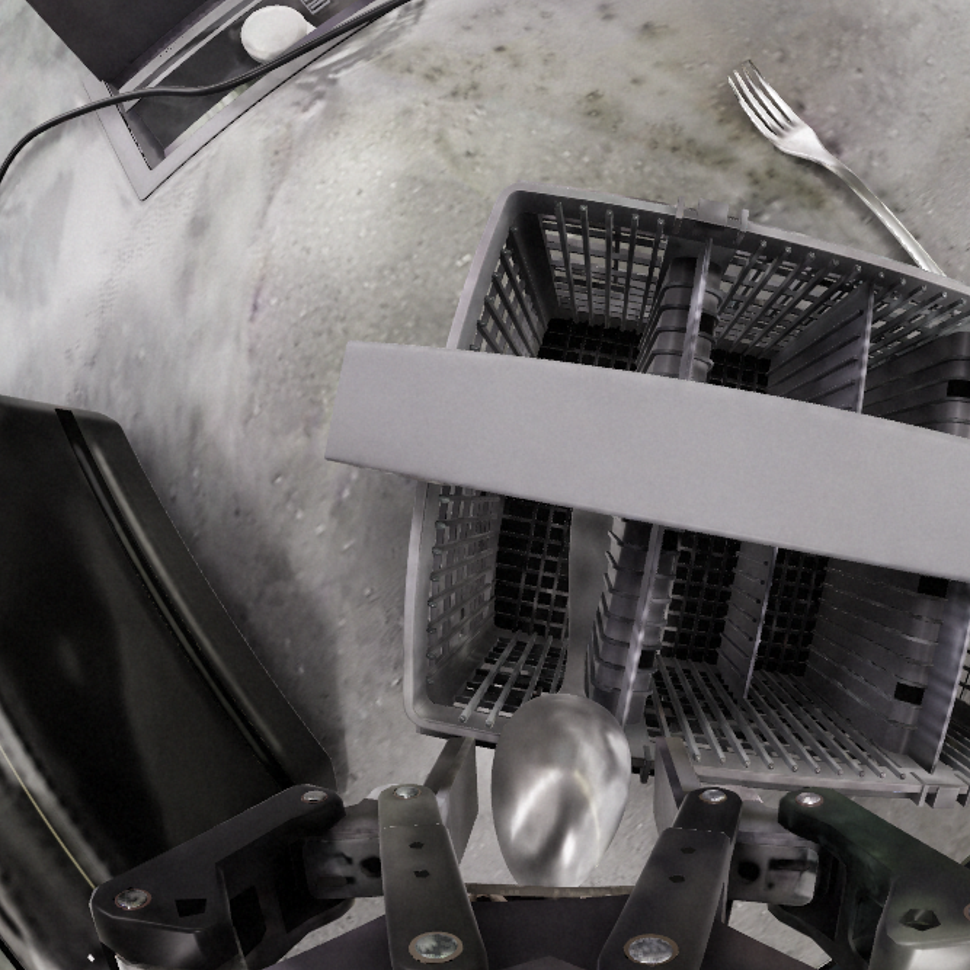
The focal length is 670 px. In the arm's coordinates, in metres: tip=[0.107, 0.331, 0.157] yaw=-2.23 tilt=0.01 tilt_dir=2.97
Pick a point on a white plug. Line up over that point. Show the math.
White plug: pixel (258, 38)
Where the gripper would land: (573, 664)
Gap right in the image ≈ -0.182 m
Gap up in the image ≈ 0.338 m
Image right, in the arm's axes = (cos(yaw), sin(yaw)) = (cos(-2.23), sin(-2.23)) = (-0.612, -0.790)
Image up, in the arm's axes = (-sin(yaw), cos(yaw)) = (0.790, -0.612)
Move = gap right · image right + gap up · image up = -0.182 · (-0.612, -0.790) + 0.338 · (0.790, -0.612) = (0.378, -0.063) m
Target = tip + move = (0.107, 0.331) + (0.378, -0.063) = (0.485, 0.268) m
Length of the move = √(0.378² + (-0.063)²) = 0.383 m
Lined up before moving (within 0.02 m)? 0.383 ≥ 0.02, so no
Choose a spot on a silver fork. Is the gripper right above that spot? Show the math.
Silver fork: pixel (803, 141)
Where the gripper would land: (573, 664)
Gap right in the image ≈ 0.111 m
Gap up in the image ≈ 0.247 m
Image right, in the arm's axes = (cos(yaw), sin(yaw)) = (cos(-2.23), sin(-2.23)) = (-0.612, -0.790)
Image up, in the arm's axes = (-sin(yaw), cos(yaw)) = (0.790, -0.612)
Move = gap right · image right + gap up · image up = 0.111 · (-0.612, -0.790) + 0.247 · (0.790, -0.612) = (0.127, -0.239) m
Target = tip + move = (0.107, 0.331) + (0.127, -0.239) = (0.234, 0.092) m
Length of the move = √(0.127² + (-0.239)²) = 0.271 m
Lined up (within 0.02 m)? 0.271 ≥ 0.02, so no
